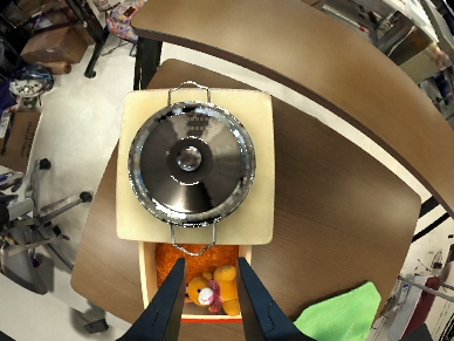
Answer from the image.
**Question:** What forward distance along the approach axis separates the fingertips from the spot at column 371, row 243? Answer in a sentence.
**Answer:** The axial distance from the jaws to the spot at column 371, row 243 is 11.8 cm.

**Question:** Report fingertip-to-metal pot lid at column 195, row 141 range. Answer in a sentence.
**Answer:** The distance separating the metal pot lid at column 195, row 141 from the fingertips is 8.8 cm.

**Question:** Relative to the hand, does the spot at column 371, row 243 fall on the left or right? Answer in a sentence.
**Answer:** To reach the spot at column 371, row 243, the hand has to go right.

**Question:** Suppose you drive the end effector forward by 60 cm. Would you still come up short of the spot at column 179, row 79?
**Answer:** Nope.

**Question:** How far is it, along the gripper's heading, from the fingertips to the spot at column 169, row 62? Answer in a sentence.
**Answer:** The approach depth from the fingertips to the spot at column 169, row 62 is about 29.3 cm.

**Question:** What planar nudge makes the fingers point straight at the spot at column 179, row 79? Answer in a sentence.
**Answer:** The lateral and vertical move bringing the gripper in line with the spot at column 179, row 79 is 4.7 cm to the left and 8.6 cm up.

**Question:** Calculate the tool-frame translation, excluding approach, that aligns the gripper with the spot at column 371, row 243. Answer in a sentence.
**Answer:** To center the spot at column 371, row 243 on the tool axis, the gripper moves 30.5 cm to the right and 14.6 cm down.

